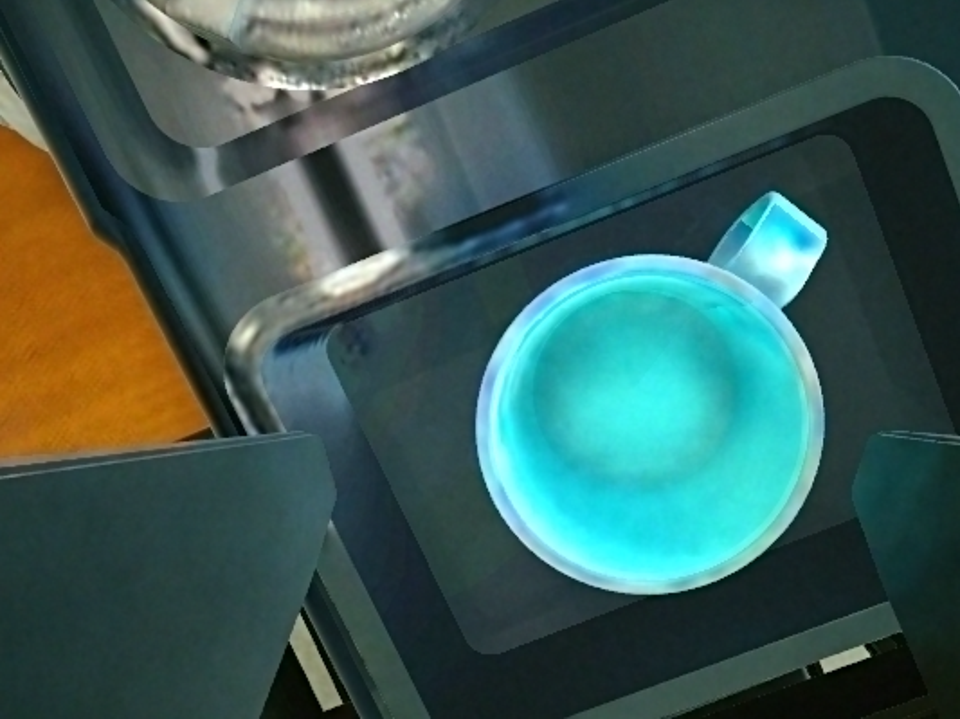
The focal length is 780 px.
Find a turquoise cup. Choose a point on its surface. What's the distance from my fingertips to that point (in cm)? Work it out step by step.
Where the fingertips would meet: at (594, 460), depth ~ 10.1 cm
Turquoise cup: at (688, 482), depth ~ 17.1 cm
Forward = object depth - fingertip depth = 17.1 - 10.1 = 7.0 cm
Right of the fingertips ~ 2.2 cm
Down from the fingertips ~ 1.4 cm
Distance = sqrt(forward**2 + right**2 + down**2) = sqrt(7.0**2 + 2.2**2 + 1.4**2) = 7.5 cm
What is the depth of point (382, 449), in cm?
17.9
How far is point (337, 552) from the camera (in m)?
0.15
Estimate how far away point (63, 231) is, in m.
0.18
